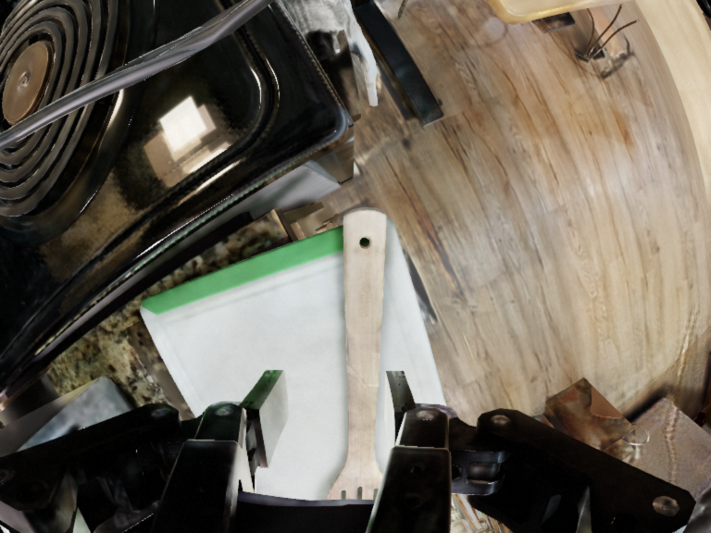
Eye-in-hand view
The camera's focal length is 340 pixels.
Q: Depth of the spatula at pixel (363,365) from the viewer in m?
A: 0.222 m
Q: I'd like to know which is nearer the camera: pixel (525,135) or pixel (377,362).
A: pixel (377,362)
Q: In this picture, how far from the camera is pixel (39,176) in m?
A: 0.136 m
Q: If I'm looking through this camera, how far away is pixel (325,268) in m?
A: 0.215 m
